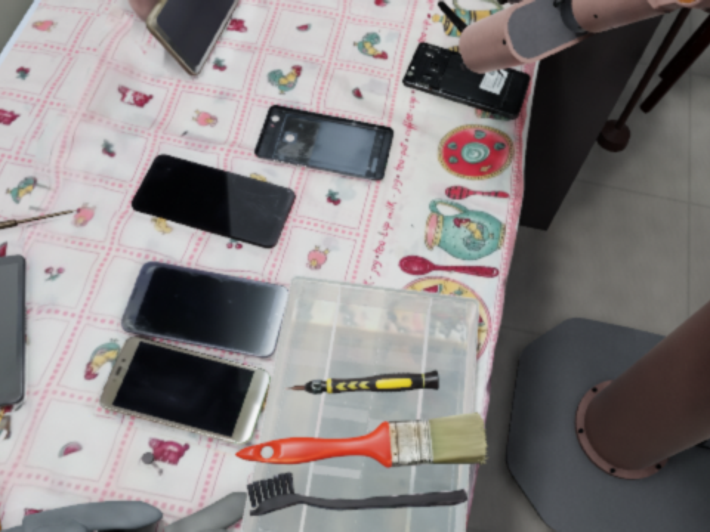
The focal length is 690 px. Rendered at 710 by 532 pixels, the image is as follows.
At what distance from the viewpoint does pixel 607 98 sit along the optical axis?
4.131 ft

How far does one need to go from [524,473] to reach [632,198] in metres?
0.779

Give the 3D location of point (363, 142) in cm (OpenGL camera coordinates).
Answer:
(1.0, 14.4, -81.1)

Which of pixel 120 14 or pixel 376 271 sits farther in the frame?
pixel 120 14

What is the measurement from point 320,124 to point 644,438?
84.2 centimetres

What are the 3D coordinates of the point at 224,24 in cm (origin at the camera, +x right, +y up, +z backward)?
(-16.3, 30.3, -87.9)

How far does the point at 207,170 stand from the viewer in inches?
30.70

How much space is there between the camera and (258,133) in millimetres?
816

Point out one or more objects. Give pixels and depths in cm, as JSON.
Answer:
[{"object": "black phone", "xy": [246, 213], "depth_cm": 75.6}, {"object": "gold phone", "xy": [147, 370], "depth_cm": 67.6}, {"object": "small black brush", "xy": [277, 501], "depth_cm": 57.3}]

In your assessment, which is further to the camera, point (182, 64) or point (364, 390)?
point (182, 64)

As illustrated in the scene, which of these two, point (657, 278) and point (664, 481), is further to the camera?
point (657, 278)

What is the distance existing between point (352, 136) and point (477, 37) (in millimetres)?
252

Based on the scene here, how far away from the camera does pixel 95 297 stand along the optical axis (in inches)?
28.11

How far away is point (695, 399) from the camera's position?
102.8 centimetres

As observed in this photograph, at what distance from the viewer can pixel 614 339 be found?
154.8 cm

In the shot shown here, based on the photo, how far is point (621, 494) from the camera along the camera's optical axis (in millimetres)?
1397

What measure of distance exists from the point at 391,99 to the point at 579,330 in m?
0.920

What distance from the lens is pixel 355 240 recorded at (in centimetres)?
75.4
